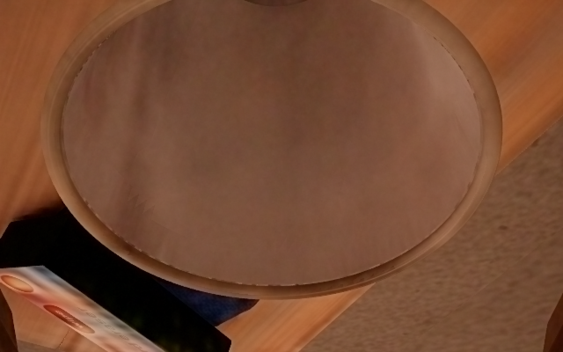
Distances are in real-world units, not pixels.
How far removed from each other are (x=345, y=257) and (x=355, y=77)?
2.57 inches

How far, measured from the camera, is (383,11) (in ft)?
0.709

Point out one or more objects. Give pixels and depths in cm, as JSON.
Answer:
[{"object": "whitish cup", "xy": [244, 157], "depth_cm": 21.8}]

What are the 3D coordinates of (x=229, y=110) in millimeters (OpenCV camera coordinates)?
(-18, -22, 227)

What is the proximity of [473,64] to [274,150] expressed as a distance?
0.317ft

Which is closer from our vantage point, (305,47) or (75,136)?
(75,136)

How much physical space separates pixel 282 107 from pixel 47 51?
0.118 m

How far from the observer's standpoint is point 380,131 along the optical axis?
206 millimetres

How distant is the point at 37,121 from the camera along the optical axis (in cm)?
31.4

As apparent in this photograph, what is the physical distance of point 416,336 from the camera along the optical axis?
128.9cm

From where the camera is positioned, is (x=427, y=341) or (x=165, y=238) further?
(x=427, y=341)

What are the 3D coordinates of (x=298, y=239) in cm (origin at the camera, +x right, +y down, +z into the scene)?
(0.5, 1.9, 20.2)

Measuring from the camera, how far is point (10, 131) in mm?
319

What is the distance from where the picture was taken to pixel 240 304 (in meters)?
0.389

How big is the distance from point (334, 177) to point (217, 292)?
5.2 cm

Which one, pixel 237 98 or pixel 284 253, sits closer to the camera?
pixel 284 253

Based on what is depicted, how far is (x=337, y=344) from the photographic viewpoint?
4.292 ft

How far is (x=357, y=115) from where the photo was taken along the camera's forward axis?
21.7 centimetres
